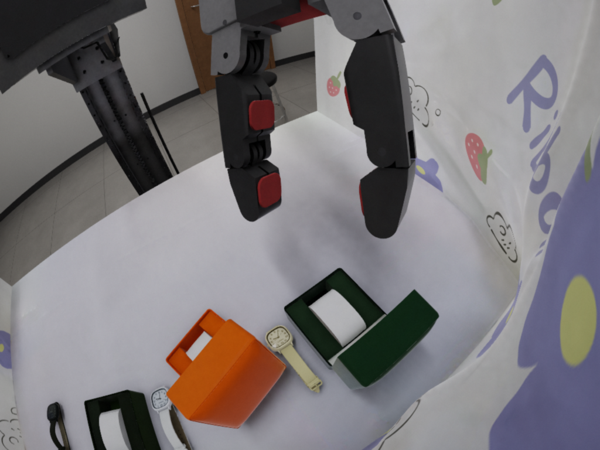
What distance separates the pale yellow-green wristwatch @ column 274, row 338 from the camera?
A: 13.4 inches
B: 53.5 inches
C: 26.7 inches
A
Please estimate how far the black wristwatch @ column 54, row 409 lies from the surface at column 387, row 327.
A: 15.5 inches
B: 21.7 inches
B
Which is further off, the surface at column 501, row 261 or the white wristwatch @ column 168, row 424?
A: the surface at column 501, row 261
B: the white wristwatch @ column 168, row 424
A
